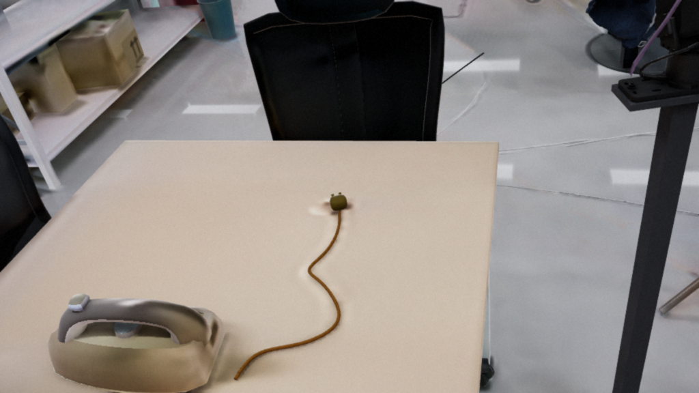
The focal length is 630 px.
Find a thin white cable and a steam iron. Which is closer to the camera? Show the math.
Thin white cable: at (588, 140), depth ≈ 270.4 cm
Steam iron: at (154, 359), depth ≈ 96.0 cm
Compare the depths: 96.0 < 270.4
Closer to the camera: steam iron
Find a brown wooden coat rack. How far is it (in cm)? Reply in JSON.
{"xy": [687, 289], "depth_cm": 186.5}
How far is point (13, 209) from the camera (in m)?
1.496
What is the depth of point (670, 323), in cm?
187.4
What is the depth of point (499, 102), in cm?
308.4
